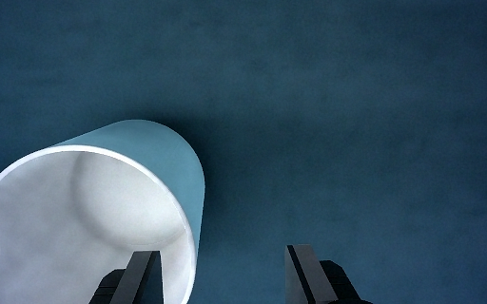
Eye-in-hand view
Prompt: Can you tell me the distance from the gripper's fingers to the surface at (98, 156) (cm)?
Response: 15.4 cm

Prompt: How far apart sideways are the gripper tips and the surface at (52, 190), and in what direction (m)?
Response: Left by 0.080 m

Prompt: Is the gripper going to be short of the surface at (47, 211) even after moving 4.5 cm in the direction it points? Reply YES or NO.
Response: YES

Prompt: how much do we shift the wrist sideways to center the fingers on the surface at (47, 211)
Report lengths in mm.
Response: Left by 81 mm

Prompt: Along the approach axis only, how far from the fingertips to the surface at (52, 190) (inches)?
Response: 4.4 in

